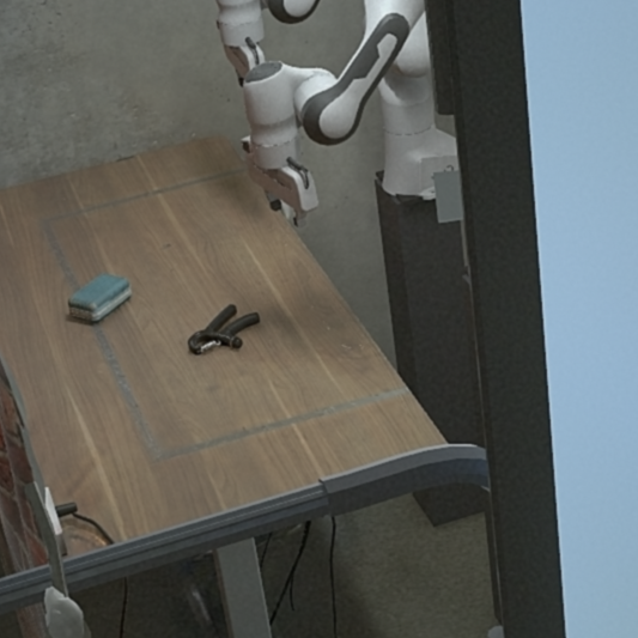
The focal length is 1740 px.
[request] What depth would a depth sensor at the camera report for the teal case at (89,304)? Measure in feet. Round it. Tell me briefly.
[reply] 11 feet or so.
[request] Is the distance from the camera to the black grip strengthener at (236,327) smaller than the distance from the camera to the spot at (472,178)?
[reply] No
[request] What's the straight distance from the teal case at (89,304) over to the spot at (475,611)? Measure in feet. Round it. Tell me briefly.
[reply] Approximately 4 feet.
[request] How far away does the spot at (368,187) sit from the point where this was shot? Measure in feet. Round it. Tell me briefly.
[reply] Around 14 feet.
[request] I want to know how far the spot at (431,463) is from the camera. Measure in feet. Round it. Tell me briefly.
[reply] It's about 5 feet away.
[request] How far into the scene is the spot at (479,274), counting from the camera? Measure in feet. Round it. Tell me briefly.
[reply] That's 4 feet.
[request] How far does the camera sit from the spot at (138,423)? Measure in feet. Round it. Tell me briefly.
[reply] Somewhere near 10 feet.
[request] Is distance camera to the spot at (475,611) smaller than 29 feet?
[reply] Yes
